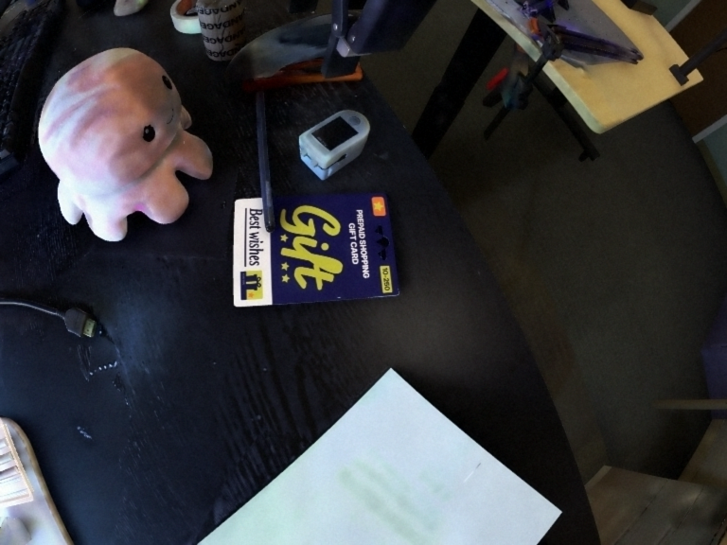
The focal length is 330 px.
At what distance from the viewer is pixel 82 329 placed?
0.689 feet

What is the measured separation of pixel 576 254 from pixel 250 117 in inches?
53.26

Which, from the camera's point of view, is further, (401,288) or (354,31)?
(401,288)

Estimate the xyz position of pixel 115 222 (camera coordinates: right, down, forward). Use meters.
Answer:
(-0.200, -0.040, 0.216)

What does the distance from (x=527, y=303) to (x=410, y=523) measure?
3.467ft

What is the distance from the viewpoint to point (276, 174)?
0.923 ft

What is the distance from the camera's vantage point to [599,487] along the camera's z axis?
88.5cm

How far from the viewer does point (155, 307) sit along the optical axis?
23.8cm

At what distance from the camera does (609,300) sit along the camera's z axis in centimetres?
118.4

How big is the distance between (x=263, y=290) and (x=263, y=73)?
0.211m

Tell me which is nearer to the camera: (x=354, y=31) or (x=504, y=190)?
(x=354, y=31)

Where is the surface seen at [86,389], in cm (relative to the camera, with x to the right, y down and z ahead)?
(-24.2, 10.2, 20.8)

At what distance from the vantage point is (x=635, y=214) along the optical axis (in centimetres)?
135.3

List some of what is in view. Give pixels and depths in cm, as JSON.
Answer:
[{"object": "pulse oximeter", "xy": [334, 144], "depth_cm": 25.8}, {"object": "dark blue gift card", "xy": [304, 237], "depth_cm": 26.9}, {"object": "pen", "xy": [260, 93], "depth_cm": 29.0}, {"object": "black video cable", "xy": [79, 326], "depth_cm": 20.9}]

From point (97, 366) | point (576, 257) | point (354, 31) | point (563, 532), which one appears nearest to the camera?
point (354, 31)

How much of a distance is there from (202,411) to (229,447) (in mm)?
36

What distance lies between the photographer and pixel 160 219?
233mm

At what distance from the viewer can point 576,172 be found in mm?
1317
